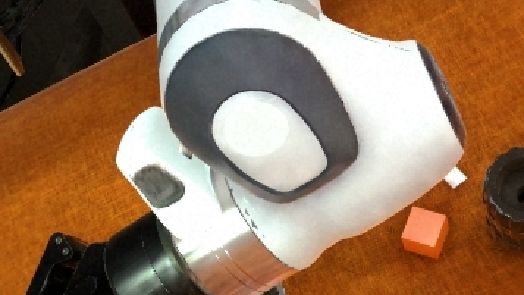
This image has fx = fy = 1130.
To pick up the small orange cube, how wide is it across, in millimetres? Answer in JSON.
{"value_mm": 31}
